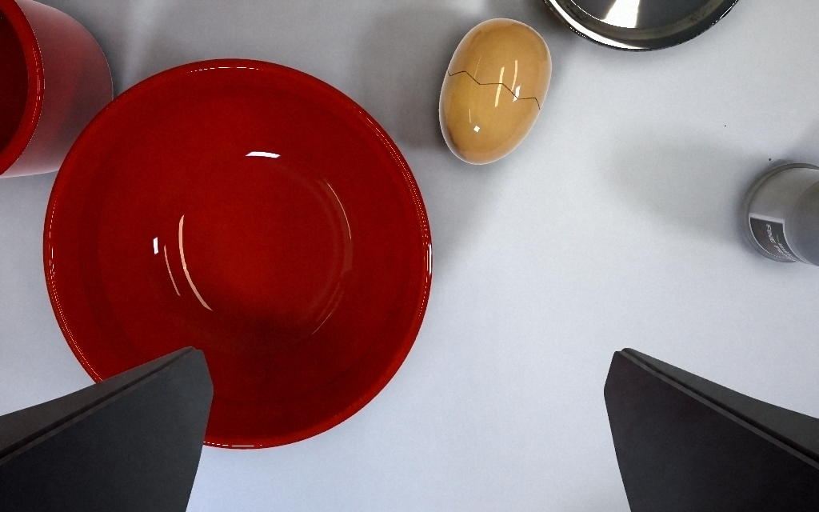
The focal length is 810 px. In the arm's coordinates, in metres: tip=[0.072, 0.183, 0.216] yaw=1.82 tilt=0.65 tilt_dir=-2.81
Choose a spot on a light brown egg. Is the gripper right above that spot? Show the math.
Light brown egg: at (474, 116)
Going straight down, the gripper lands at: (442, 222)
Gap right in the picture ≈ 0.014 m
Gap up in the picture ≈ 0.048 m
Picture right, in the arm's axes = (cos(yaw), sin(yaw)) = (cos(1.82), sin(1.82)) = (-0.247, 0.969)
Picture up, in the arm's axes = (-sin(yaw), cos(yaw)) = (-0.969, -0.247)
Move = gap right · picture right + gap up · picture up = 0.014 · (-0.247, 0.969) + 0.048 · (-0.969, -0.247) = (-0.050, 0.002) m
Goal = tip + move = (0.072, 0.183) + (-0.050, 0.002) = (0.022, 0.185) m
Length of the move = √((-0.050)² + 0.002²) = 0.050 m
Lined up (within 0.02 m)? 0.050 ≥ 0.02, so no
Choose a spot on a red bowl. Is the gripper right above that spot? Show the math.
Red bowl: at (243, 173)
Going straight down, the gripper lands at: (442, 222)
Gap right in the picture ≈ -0.094 m
Gap up in the picture ≈ 0.023 m
Picture right, in the arm's axes = (cos(yaw), sin(yaw)) = (cos(1.82), sin(1.82)) = (-0.247, 0.969)
Picture up, in the arm's axes = (-sin(yaw), cos(yaw)) = (-0.969, -0.247)
Move = gap right · picture right + gap up · picture up = -0.094 · (-0.247, 0.969) + 0.023 · (-0.969, -0.247) = (0.001, -0.097) m
Goal = tip + move = (0.072, 0.183) + (0.001, -0.097) = (0.073, 0.086) m
Length of the move = √(0.001² + (-0.097)²) = 0.097 m
Lined up (within 0.02 m)? 0.097 ≥ 0.02, so no
